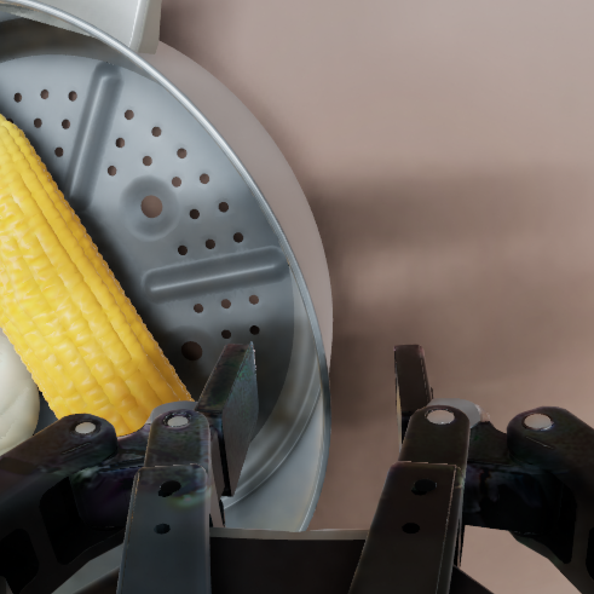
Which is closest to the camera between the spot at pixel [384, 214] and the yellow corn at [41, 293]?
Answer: yellow corn at [41, 293]
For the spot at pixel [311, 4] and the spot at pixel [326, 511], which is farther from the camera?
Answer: spot at pixel [326, 511]
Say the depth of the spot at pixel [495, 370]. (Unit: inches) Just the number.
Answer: 10.0
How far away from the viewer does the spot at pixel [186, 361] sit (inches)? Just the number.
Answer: 10.4
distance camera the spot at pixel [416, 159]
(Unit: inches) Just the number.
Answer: 9.0
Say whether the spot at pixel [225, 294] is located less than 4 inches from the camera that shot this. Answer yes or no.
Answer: no
